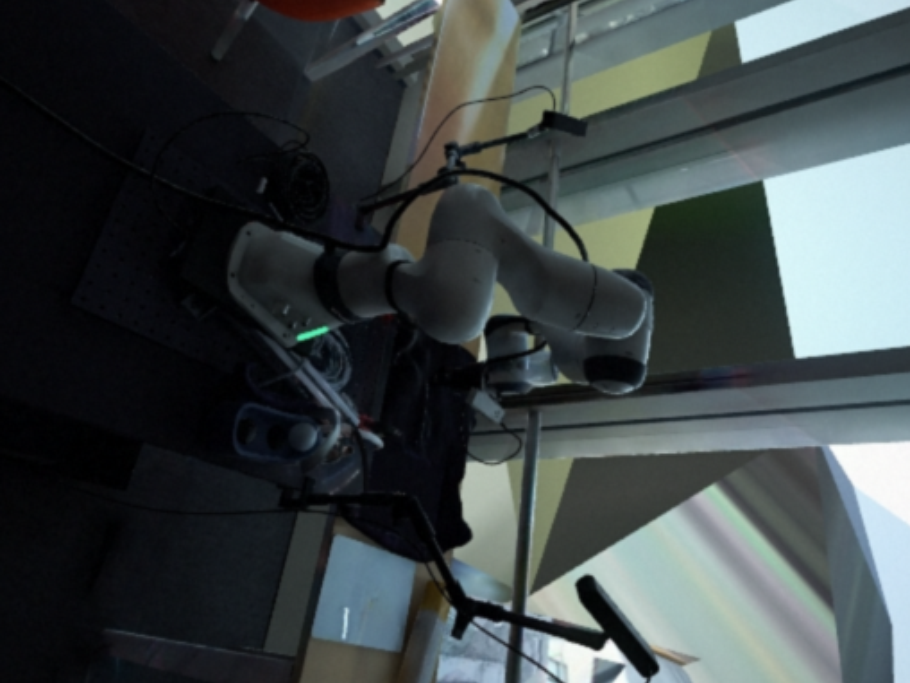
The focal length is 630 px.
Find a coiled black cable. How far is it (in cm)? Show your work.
Pixel: (309, 164)
Opposite edges: (268, 174), (331, 198)
Apparent size = sqrt((331 - 268)**2 + (198 - 174)**2) = 67 px
True size ~ 13.4 cm
Depth = focal length * true size / apparent size = 630 * 13.4 / 67 = 126.0 cm
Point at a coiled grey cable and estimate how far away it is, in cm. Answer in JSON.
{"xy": [346, 364], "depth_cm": 122.3}
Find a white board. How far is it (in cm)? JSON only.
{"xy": [382, 608], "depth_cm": 140.2}
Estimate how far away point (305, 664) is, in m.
1.206
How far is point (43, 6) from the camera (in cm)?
85.8
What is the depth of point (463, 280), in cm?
84.6
